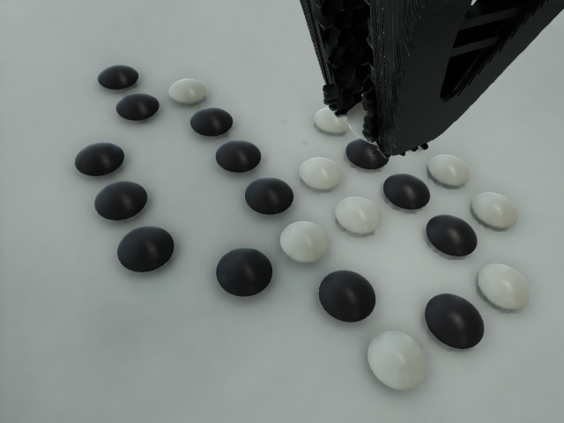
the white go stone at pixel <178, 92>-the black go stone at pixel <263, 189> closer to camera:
The black go stone.
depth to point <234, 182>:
16.6 cm.
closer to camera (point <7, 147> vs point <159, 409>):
Point <159, 409>.
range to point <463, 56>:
7.7 cm.
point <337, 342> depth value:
12.9 cm.
